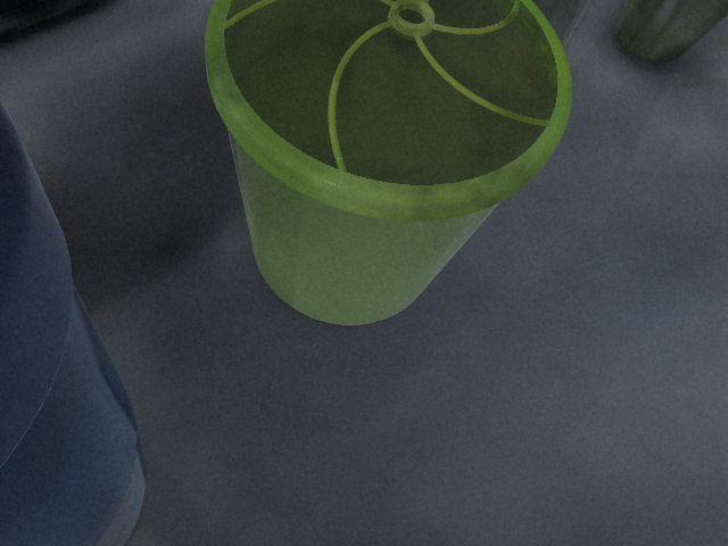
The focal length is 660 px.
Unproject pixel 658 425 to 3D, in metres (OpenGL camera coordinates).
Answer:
(0.091, -0.048, -0.206)

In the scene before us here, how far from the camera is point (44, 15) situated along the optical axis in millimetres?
232

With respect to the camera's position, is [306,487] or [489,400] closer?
[306,487]

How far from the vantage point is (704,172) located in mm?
260

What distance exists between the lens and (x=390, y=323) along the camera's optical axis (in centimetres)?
20.8

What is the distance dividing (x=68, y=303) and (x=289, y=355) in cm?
12.2

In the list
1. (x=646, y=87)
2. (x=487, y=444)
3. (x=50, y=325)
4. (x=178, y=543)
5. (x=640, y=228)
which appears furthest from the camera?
(x=646, y=87)

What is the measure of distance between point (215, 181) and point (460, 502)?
0.127 m

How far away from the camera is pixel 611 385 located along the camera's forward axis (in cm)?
21.0

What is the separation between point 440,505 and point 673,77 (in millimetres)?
210

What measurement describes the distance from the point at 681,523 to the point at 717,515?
12mm

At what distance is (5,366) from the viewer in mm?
61

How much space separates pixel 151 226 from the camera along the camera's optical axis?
0.690ft

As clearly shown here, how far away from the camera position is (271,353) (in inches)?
7.75

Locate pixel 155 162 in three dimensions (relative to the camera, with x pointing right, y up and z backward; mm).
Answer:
(-70, 37, -222)

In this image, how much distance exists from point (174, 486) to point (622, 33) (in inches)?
9.80

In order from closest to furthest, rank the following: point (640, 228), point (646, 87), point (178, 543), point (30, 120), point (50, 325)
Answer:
point (50, 325) < point (178, 543) < point (30, 120) < point (640, 228) < point (646, 87)

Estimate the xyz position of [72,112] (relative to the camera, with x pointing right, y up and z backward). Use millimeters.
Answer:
(-100, 55, -226)

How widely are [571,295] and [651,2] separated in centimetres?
12.6

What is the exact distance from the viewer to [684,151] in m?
0.263

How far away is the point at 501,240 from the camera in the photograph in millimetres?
229

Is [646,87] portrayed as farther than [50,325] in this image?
Yes

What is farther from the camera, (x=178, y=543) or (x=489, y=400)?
(x=489, y=400)
